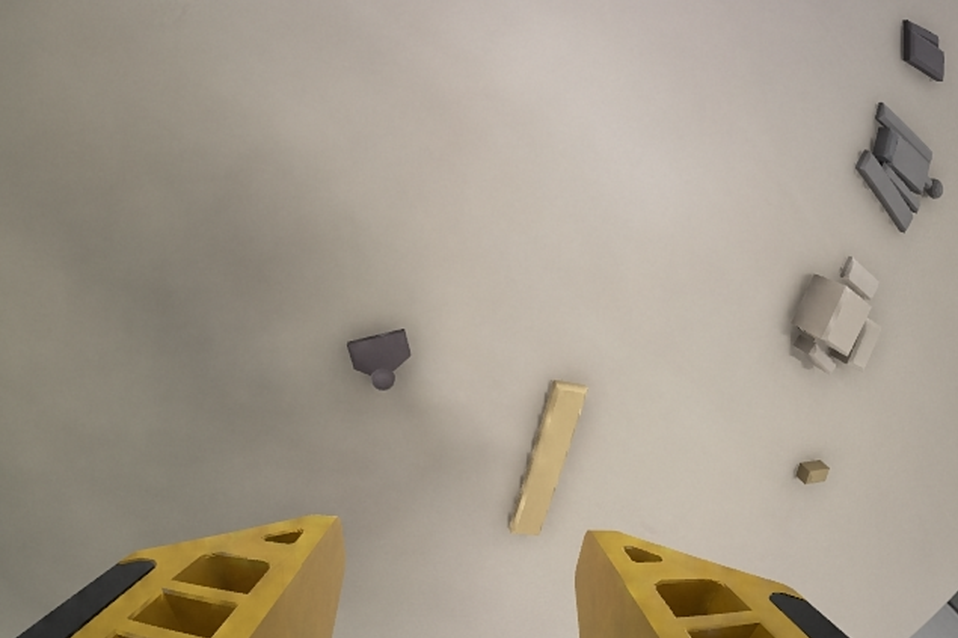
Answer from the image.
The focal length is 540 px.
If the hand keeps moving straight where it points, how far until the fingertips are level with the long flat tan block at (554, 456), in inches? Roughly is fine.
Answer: 2 in
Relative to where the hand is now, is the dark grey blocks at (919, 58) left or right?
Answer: right
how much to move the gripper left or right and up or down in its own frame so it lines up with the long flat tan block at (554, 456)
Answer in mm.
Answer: right by 26 mm; down by 23 mm
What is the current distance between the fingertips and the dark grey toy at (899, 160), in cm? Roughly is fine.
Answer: 18 cm
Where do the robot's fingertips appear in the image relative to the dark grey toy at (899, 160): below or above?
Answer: below
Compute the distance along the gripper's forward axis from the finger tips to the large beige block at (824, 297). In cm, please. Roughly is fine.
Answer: 7 cm
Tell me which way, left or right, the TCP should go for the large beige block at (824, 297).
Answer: right
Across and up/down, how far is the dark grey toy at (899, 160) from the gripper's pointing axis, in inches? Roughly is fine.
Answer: right by 6 in; up by 3 in
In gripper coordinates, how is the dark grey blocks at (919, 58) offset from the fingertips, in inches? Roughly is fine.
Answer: right by 6 in; up by 4 in; forward by 3 in
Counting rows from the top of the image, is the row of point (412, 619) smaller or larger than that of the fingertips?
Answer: larger
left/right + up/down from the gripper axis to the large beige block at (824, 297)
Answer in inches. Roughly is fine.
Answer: right by 4 in; up by 1 in
